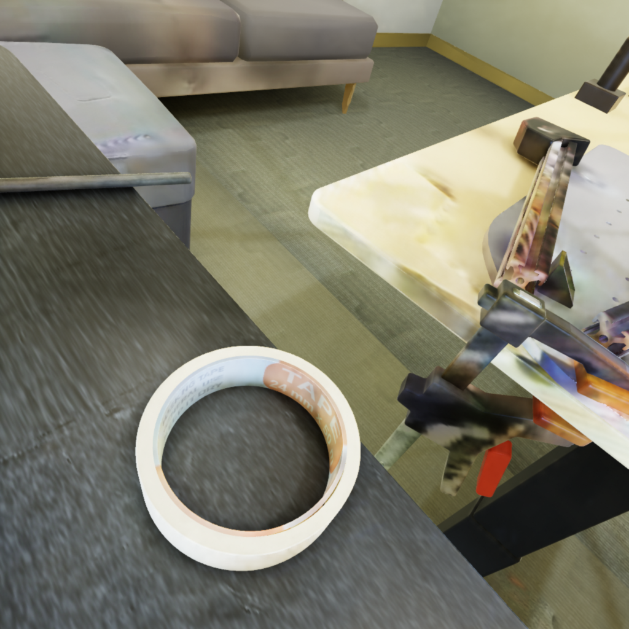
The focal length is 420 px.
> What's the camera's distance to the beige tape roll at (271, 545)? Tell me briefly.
Estimated at 151 mm.
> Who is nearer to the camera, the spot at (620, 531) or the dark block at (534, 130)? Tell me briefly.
The dark block at (534, 130) is in front.
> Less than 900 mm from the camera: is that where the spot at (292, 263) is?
No
